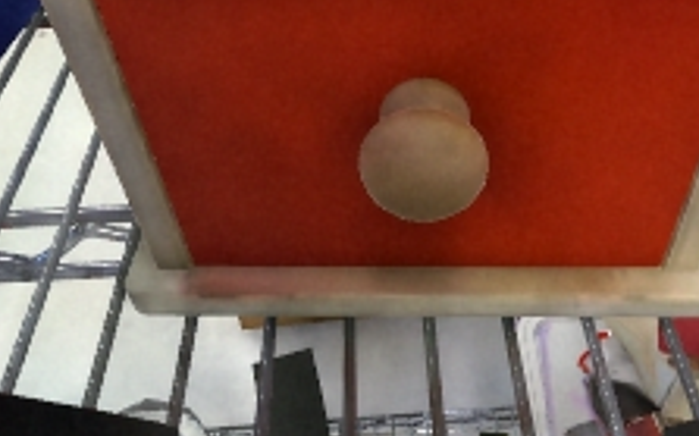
the point at (409, 76) camera depth	13.9 centimetres.
the wooden drawer box at pixel (305, 42) vs the point at (374, 283) closest	The wooden drawer box at pixel (305, 42).
measured distance the wooden drawer box at pixel (305, 42) to the point at (79, 17)	3.9 centimetres.
